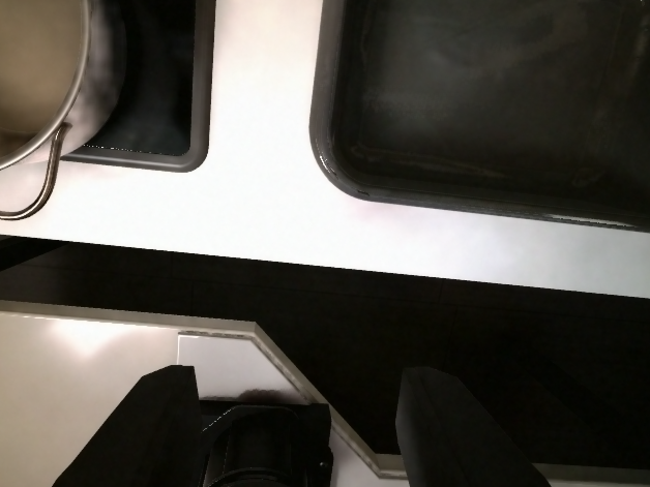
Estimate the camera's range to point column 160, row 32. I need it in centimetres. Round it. 17 centimetres
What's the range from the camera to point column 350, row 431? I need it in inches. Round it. 16 inches
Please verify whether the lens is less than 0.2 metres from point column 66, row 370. nope
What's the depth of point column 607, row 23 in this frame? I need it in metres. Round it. 0.25 metres
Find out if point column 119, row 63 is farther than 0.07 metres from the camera yep
